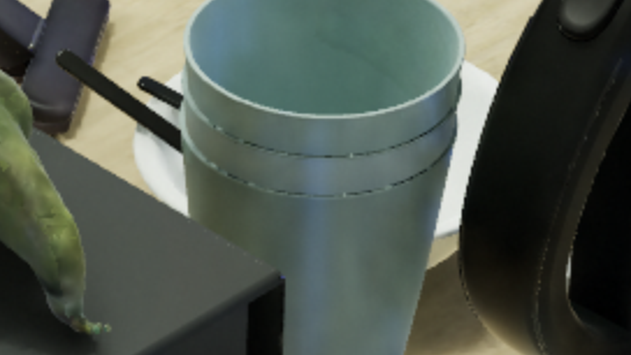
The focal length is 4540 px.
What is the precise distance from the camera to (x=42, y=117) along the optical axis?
166.7 centimetres

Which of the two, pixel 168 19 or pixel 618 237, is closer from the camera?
pixel 618 237

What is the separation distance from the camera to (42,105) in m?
1.668

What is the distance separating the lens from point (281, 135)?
140.9 cm

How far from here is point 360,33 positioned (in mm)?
1483

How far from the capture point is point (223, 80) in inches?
58.10

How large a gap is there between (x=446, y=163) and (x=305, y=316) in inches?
2.63

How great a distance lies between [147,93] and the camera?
5.572ft

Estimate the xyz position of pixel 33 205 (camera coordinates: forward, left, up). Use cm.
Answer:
(121.5, 7.5, -0.7)

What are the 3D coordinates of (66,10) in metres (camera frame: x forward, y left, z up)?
(1.719, 0.094, 0.063)

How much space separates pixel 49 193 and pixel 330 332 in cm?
25.7

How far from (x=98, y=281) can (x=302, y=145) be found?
0.571 ft

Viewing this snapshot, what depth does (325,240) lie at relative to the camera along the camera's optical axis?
56.38 inches

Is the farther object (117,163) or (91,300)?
(117,163)

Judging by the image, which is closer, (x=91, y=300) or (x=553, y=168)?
(x=91, y=300)

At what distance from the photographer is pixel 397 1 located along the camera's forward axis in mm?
1471

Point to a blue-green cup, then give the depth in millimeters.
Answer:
(247, 165), 1422 millimeters

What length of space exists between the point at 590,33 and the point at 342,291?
122 millimetres
